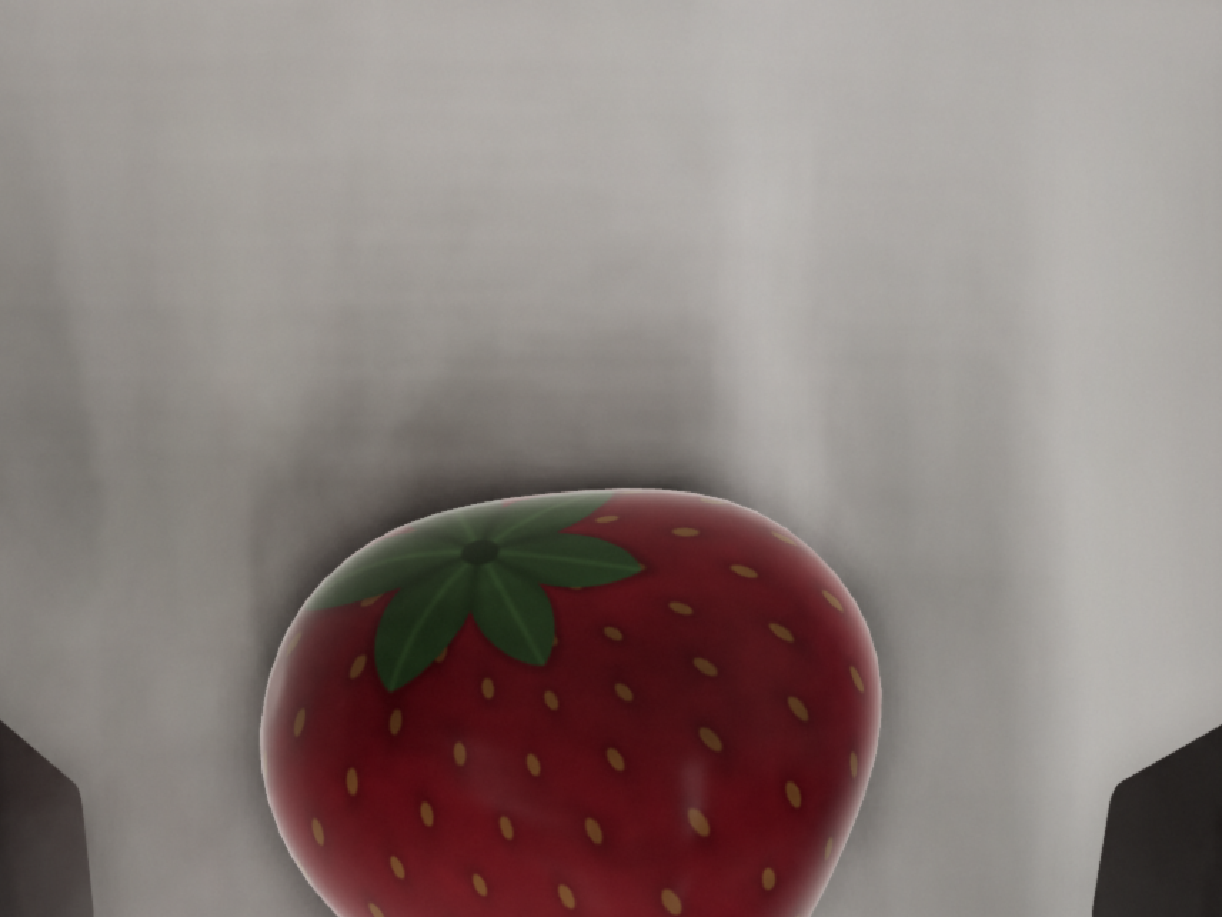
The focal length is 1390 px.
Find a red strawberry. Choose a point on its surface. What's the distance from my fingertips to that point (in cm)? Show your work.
Where the fingertips would meet: pixel (593, 849), depth ≈ 10.0 cm
Red strawberry: pixel (581, 697), depth ≈ 9.8 cm
Forward = object depth - fingertip depth = 9.8 - 10.0 = -0.2 cm
Right of the fingertips ≈ -0.1 cm
Down from the fingertips ≈ -1.1 cm
Straight-line distance = √(forward² + right² + down²) = √((-0.2)² + (-0.1)² + (-1.1)²) = 1.1 cm
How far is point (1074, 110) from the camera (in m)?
0.13
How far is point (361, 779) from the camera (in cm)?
10.3
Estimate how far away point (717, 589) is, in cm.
10.2
